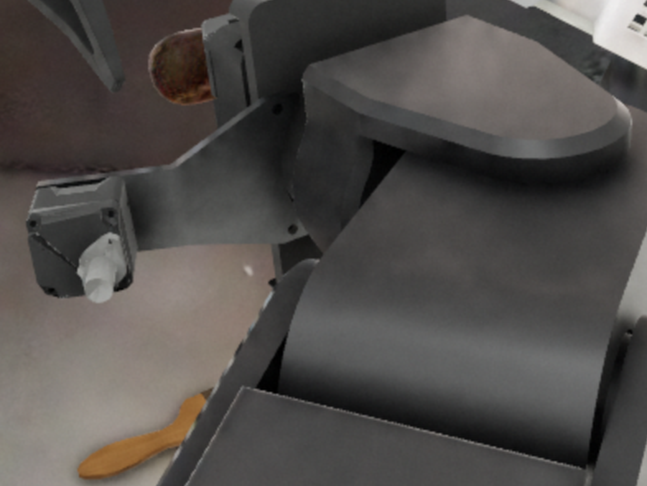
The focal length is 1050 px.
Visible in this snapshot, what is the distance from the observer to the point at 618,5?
1.969 feet

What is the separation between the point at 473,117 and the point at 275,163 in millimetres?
82

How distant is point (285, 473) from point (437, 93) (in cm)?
11.2

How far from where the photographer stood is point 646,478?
183 mm

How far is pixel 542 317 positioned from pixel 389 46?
0.11 m

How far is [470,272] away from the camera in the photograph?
0.20 m

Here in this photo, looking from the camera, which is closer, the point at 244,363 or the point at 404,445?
the point at 404,445

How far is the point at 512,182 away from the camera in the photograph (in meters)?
0.23

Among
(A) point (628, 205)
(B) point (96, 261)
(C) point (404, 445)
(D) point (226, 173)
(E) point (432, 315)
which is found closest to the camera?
(C) point (404, 445)

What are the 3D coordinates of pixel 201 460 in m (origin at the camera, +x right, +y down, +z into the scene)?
(-0.021, 0.037, 0.181)

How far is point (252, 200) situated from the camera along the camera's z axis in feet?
1.01

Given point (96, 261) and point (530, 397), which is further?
point (96, 261)

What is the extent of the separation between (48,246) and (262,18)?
0.280ft

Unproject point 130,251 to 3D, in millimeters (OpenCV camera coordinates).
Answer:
(-53, 2, 288)

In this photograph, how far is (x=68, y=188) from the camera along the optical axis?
0.944 ft

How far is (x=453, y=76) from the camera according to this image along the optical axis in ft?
0.85

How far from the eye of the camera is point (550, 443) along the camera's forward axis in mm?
183

